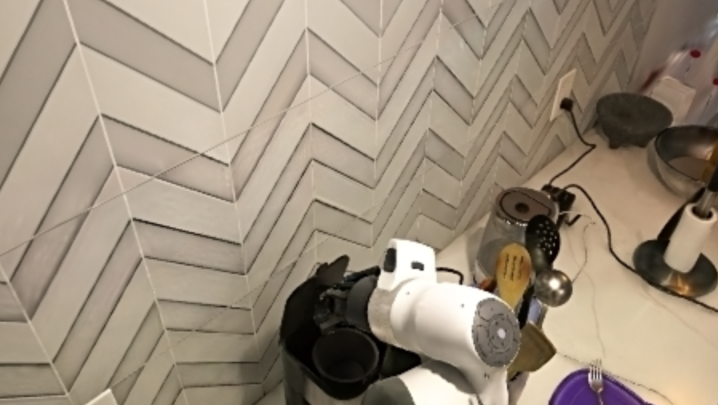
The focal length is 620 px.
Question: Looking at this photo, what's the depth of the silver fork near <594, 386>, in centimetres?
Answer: 120.5 cm.

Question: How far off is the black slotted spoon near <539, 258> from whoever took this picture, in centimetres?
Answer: 111.6 cm.

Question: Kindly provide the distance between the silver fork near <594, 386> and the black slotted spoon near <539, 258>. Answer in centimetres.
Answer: 30.3 cm.

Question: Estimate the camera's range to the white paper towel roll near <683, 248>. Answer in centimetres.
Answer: 138.2 cm.

